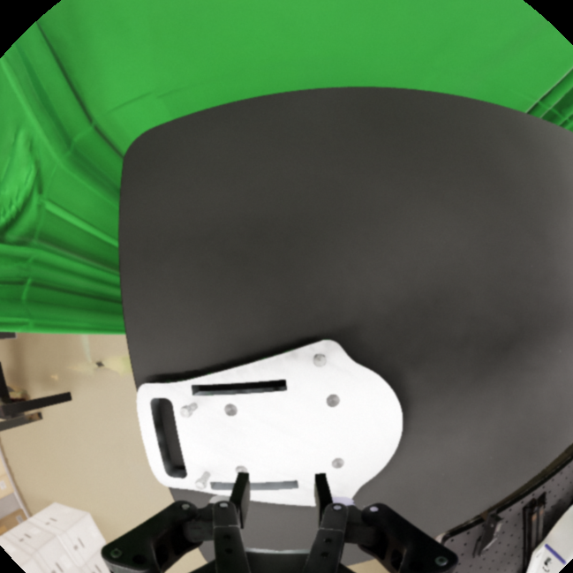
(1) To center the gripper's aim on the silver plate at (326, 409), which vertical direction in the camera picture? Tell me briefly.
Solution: Up.
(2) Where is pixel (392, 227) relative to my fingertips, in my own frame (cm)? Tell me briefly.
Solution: Roughly 12.1 centimetres right, 22.3 centimetres up and 10.3 centimetres forward.
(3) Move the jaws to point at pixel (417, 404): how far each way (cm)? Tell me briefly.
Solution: Correction is 14.5 centimetres right and 2.2 centimetres up.
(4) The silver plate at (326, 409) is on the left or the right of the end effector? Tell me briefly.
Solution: Right, I think.
